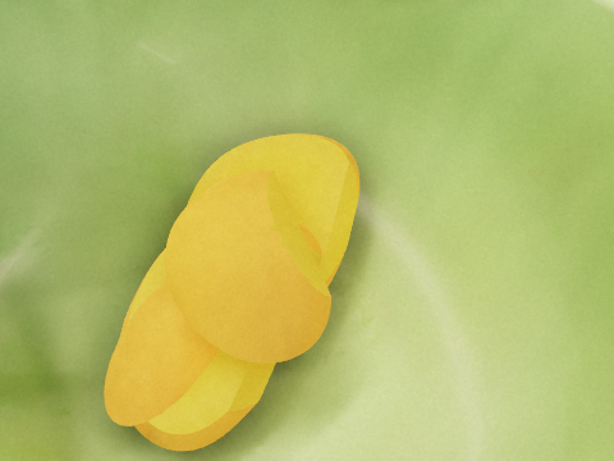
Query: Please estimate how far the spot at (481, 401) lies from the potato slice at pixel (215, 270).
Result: Around 5.5 centimetres.
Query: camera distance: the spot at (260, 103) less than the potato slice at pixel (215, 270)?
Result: No
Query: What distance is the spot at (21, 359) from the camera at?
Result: 9.0 centimetres, roughly.
